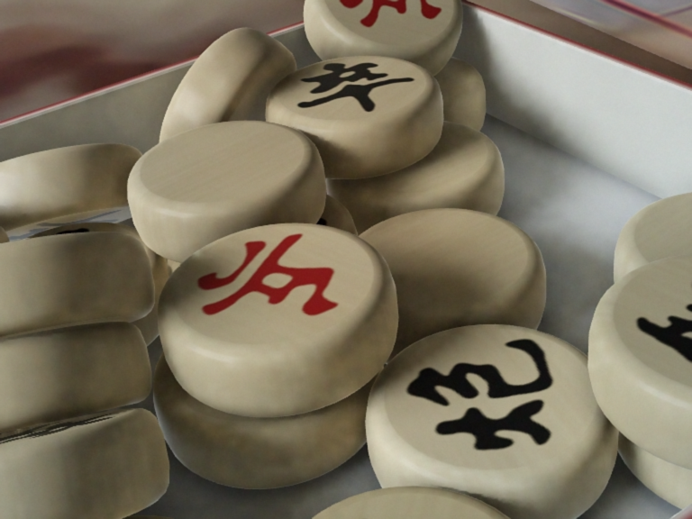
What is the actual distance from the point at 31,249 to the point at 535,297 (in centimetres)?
10.2

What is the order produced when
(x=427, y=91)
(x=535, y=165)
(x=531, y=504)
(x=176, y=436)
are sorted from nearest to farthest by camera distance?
(x=531, y=504) < (x=176, y=436) < (x=427, y=91) < (x=535, y=165)

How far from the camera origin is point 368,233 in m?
0.24

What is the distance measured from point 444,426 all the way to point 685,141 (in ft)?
0.37

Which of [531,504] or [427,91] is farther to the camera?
[427,91]

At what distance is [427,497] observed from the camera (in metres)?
0.17

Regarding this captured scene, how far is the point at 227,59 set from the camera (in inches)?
10.36

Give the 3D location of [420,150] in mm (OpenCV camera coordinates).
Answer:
(19, -27, 259)

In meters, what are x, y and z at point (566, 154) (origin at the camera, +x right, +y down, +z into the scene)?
(0.062, -0.029, 0.292)

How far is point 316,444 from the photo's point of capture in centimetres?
19.1

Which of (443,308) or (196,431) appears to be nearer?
(196,431)

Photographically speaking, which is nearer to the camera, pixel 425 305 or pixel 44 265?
pixel 44 265

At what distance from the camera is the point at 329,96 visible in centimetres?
26.4

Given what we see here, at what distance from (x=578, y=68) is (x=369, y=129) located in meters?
0.06

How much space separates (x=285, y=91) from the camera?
10.60 inches

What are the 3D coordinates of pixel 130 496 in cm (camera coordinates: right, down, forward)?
(-3.4, 3.8, 16.6)

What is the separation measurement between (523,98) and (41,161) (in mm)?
138

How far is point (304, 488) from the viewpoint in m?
0.20

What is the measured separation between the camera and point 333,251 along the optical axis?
0.20 meters

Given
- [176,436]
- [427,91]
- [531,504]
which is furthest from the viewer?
[427,91]

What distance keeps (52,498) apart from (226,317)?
4.7cm

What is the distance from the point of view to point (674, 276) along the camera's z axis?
18.6 cm

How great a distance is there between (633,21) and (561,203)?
12.4cm
